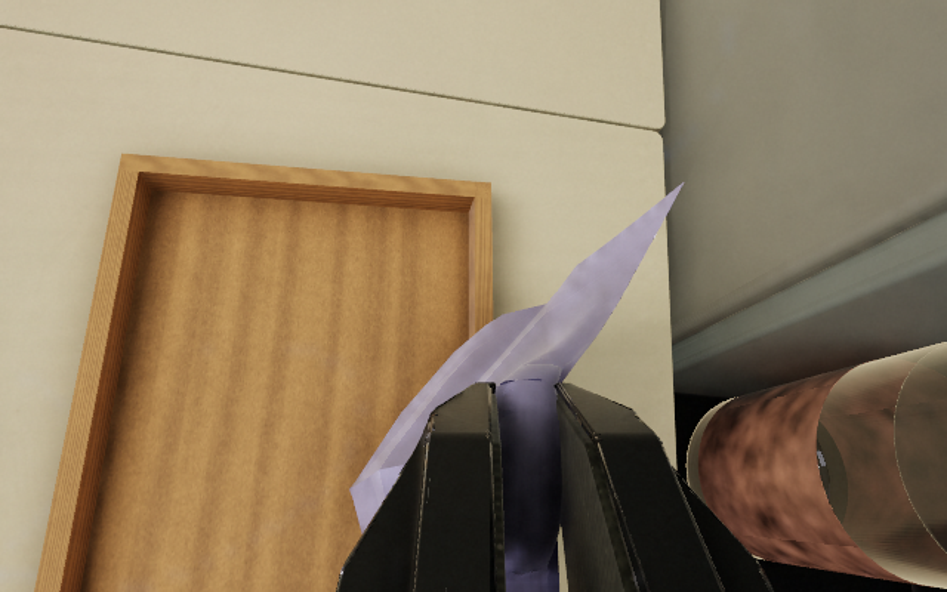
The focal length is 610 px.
<question>How far am I from the wooden tray near (201, 175), measured at the fingertips?</question>
<answer>21.6 cm</answer>
